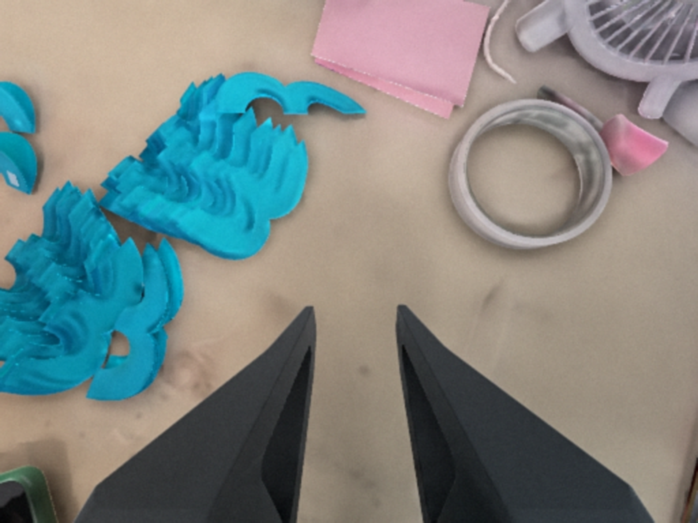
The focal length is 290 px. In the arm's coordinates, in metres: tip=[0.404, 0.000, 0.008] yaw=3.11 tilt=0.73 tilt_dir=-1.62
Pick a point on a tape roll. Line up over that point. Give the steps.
Tape roll: pixel (558, 115)
Where the gripper would land: (354, 310)
Gap right in the image ≈ 0.129 m
Gap up in the image ≈ 0.118 m
Image right, in the arm's axes = (cos(yaw), sin(yaw)) = (cos(3.11), sin(3.11)) = (-1.000, 0.032)
Image up, in the arm's axes = (-sin(yaw), cos(yaw)) = (-0.032, -1.000)
Move = gap right * image right + gap up * image up = 0.129 * (-1.000, 0.032) + 0.118 * (-0.032, -1.000) = (-0.133, -0.114) m
Target = tip + move = (0.404, 0.000) + (-0.133, -0.114) = (0.271, -0.114) m
Length of the move = sqrt((-0.133)^2 + (-0.114)^2) = 0.175 m
Lined up already (within 0.02 m)? 0.175 >= 0.02, so no
